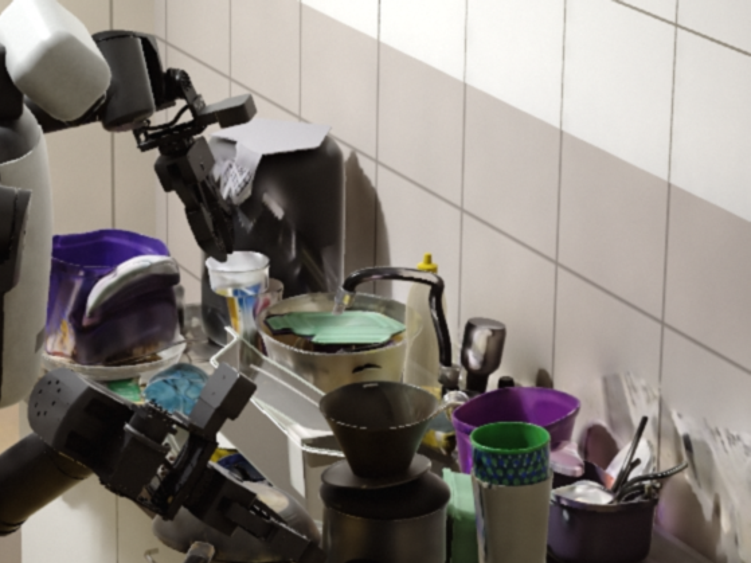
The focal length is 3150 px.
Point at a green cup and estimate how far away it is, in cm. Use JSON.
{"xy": [497, 457], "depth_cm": 365.8}
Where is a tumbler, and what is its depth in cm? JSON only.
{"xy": [504, 546], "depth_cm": 369.5}
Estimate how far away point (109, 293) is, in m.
4.405
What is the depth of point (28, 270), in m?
3.626
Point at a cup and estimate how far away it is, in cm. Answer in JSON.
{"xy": [239, 269], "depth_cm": 452.3}
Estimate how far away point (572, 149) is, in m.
4.032
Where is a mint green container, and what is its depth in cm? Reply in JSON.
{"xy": [328, 324], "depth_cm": 440.4}
